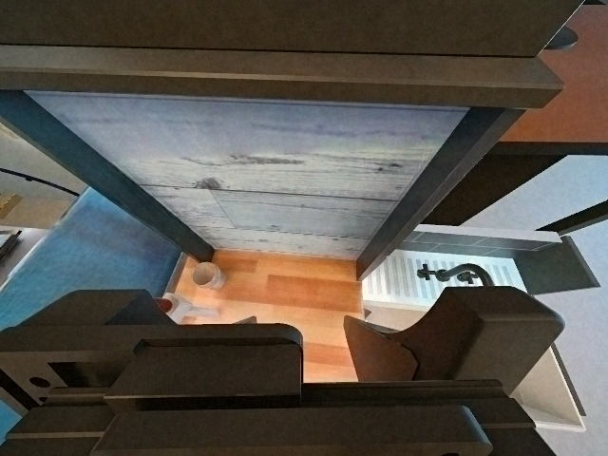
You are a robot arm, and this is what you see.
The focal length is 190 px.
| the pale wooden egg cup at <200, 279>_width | 4.6 cm. |
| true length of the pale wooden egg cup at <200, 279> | 6.9 cm. |
